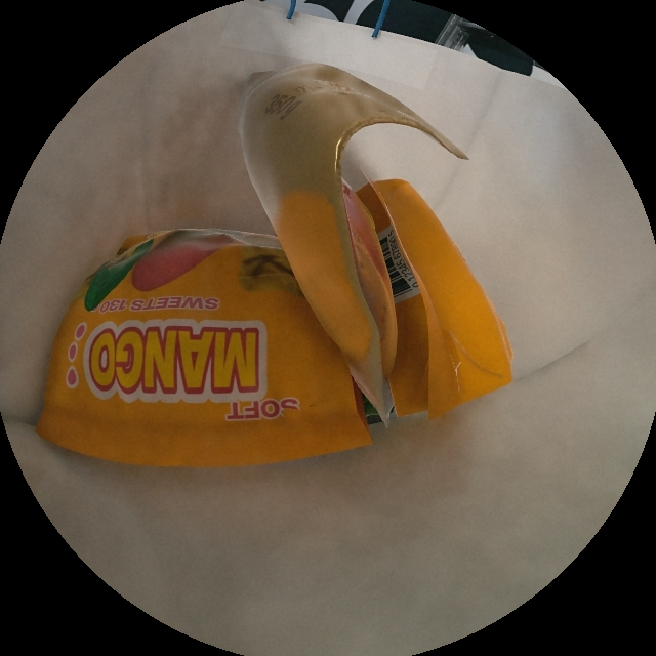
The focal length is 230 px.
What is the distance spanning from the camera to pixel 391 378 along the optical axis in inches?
3.33

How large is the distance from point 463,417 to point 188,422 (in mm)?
159

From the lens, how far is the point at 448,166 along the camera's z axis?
136 millimetres

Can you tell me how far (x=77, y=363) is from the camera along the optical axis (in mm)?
45

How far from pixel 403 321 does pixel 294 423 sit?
0.173ft

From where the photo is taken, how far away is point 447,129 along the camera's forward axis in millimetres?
113

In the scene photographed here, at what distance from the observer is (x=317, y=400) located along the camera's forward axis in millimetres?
74

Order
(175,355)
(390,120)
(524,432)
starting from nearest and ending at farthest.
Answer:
(390,120) < (175,355) < (524,432)

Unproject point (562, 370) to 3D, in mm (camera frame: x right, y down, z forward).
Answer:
(121, 22, 76)

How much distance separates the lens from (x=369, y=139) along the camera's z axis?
0.148 m

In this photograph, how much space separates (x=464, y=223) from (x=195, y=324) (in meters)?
0.187

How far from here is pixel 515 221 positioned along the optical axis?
0.333 ft

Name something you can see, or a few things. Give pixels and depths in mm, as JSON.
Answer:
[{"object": "yellow-orange snack bag", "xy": [175, 384], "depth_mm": 59}]

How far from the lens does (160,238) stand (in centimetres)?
9.0

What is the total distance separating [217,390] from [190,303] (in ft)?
0.099

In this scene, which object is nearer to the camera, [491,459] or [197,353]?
[197,353]

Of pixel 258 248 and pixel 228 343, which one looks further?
pixel 258 248

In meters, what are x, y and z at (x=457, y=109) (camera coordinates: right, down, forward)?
(0.094, -0.158, 0.096)
